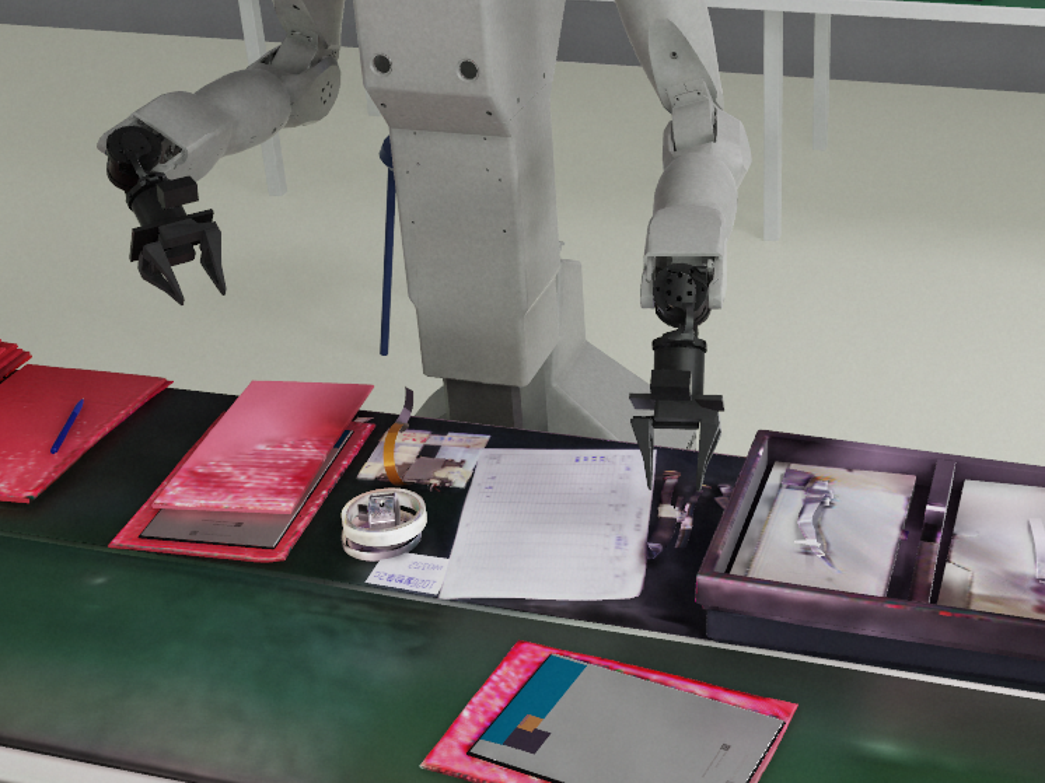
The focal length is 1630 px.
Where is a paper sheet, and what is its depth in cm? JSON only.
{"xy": [504, 518], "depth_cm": 181.0}
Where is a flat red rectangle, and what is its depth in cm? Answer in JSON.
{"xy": [299, 524], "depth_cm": 180.5}
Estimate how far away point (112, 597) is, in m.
1.712
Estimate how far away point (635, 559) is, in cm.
173.8
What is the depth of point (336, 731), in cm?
152.2
